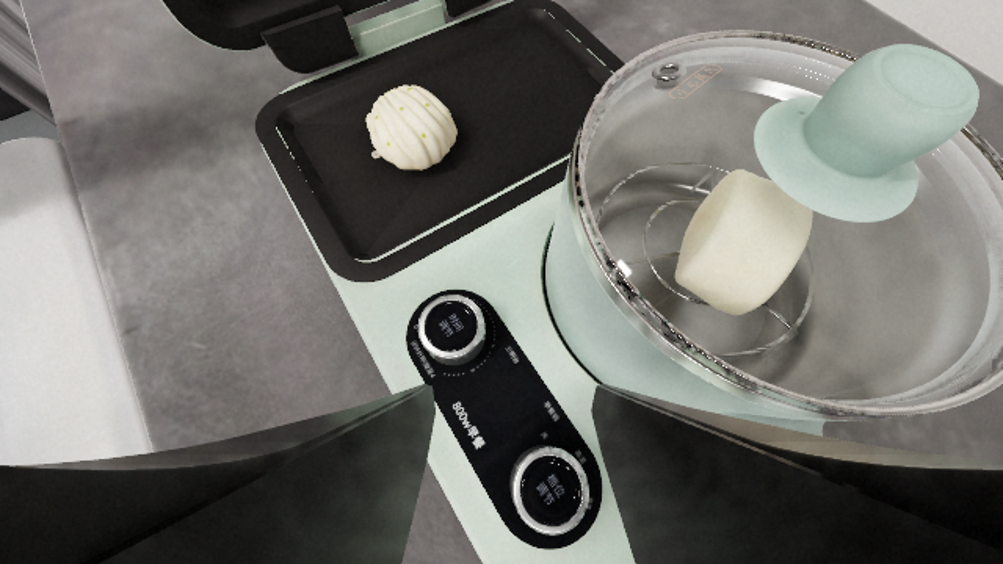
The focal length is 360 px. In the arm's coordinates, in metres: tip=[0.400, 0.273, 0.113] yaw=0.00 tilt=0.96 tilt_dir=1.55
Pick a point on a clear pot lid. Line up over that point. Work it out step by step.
Clear pot lid: at (798, 278)
Going straight down, the gripper lands at: (505, 410)
Offset right in the image: about 0.080 m
Offset up in the image: about 0.031 m
Image right, in the arm's axes = (cos(yaw), sin(yaw)) = (cos(0.00), sin(0.00)) = (1.000, 0.000)
Image up, in the arm's axes = (-sin(yaw), cos(yaw)) = (0.000, 1.000)
Move = offset right * image right + offset up * image up = 0.080 * (1.000, 0.000) + 0.031 * (0.000, 1.000) = (0.080, 0.031) m
Target = tip + move = (0.400, 0.273) + (0.080, 0.031) = (0.480, 0.304) m
Distance to move = sqrt(0.080^2 + 0.031^2) = 0.086 m
Lined up before moving (within 0.02 m)? 0.086 >= 0.02, so no
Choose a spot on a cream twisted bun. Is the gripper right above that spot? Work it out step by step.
Cream twisted bun: at (411, 119)
Going straight down, the gripper lands at: (505, 410)
Offset right in the image: about -0.057 m
Offset up in the image: about 0.164 m
Image right, in the arm's axes = (cos(yaw), sin(yaw)) = (cos(0.00), sin(0.00)) = (1.000, 0.000)
Image up, in the arm's axes = (-sin(yaw), cos(yaw)) = (0.000, 1.000)
Move = offset right * image right + offset up * image up = -0.057 * (1.000, 0.000) + 0.164 * (0.000, 1.000) = (-0.057, 0.164) m
Target = tip + move = (0.400, 0.273) + (-0.057, 0.164) = (0.343, 0.437) m
Distance to move = sqrt((-0.057)^2 + 0.164^2) = 0.174 m
Lined up (within 0.02 m)? 0.174 >= 0.02, so no
